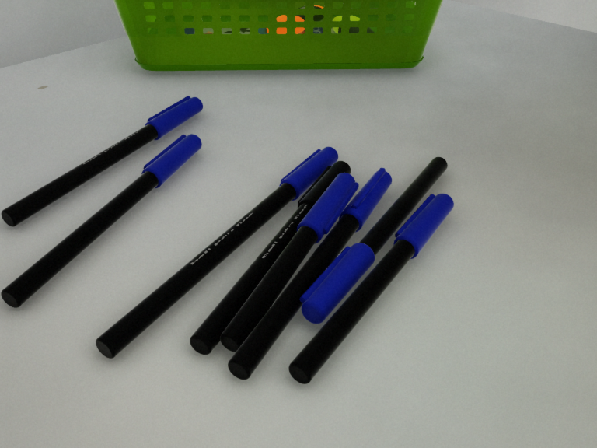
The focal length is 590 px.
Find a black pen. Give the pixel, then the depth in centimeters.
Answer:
(179, 280), 23.8 centimeters

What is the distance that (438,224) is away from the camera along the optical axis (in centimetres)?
27.6

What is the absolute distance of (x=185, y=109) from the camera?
14.60 inches

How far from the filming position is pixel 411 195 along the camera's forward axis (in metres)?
0.293

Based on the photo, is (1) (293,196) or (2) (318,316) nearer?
(2) (318,316)

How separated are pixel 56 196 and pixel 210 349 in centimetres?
13.6

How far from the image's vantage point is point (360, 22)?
431 mm

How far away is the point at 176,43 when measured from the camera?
0.433 meters

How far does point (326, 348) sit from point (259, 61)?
29.1 cm

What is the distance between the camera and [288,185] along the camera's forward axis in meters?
0.297

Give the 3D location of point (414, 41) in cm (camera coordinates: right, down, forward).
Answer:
(8.8, -13.7, 44.4)

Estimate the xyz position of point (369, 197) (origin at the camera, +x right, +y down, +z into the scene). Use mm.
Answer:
(35, -13, 288)

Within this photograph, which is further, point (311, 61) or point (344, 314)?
point (311, 61)

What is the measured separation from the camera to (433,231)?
0.272 metres

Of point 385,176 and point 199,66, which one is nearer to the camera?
point 385,176

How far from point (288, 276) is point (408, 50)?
0.890ft

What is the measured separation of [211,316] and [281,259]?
0.130 ft

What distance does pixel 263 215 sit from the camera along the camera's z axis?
27.9cm
